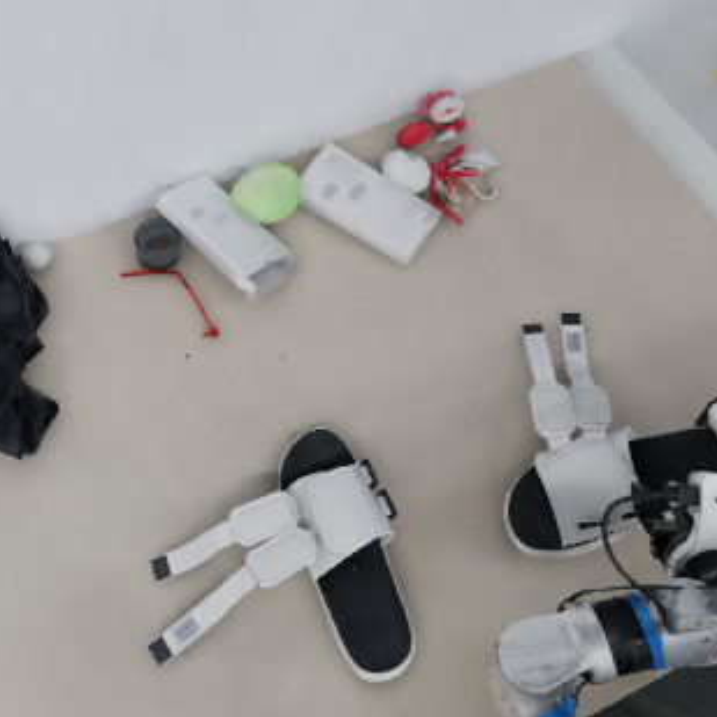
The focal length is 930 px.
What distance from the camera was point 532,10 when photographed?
1335 mm

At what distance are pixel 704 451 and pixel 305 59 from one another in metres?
0.652

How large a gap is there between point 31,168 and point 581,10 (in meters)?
0.858

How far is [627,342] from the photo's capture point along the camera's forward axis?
1288 mm

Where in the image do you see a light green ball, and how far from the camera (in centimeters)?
(263, 186), 125.1 centimeters

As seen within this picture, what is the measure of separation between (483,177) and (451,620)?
2.008ft

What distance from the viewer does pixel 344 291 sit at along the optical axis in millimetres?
1259

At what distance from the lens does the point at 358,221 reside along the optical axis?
1.281m

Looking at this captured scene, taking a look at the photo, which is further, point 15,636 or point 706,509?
point 15,636

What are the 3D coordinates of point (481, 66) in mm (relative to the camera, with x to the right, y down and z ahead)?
(184, -445, 1397)

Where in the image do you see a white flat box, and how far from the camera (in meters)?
(390,228), 1.284 meters

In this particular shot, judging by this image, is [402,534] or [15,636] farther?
[402,534]

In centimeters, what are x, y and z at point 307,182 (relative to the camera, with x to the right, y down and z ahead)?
(-7.4, -25.2, 129.7)

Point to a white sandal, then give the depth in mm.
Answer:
(314, 502), 1085 mm

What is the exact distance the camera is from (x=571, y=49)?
4.900ft

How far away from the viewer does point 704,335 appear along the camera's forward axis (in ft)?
4.296

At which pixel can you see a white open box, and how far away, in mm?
(221,235), 1206 mm

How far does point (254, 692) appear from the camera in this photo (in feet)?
3.415

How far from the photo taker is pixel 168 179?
1.240 metres

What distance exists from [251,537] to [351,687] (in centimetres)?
18.3
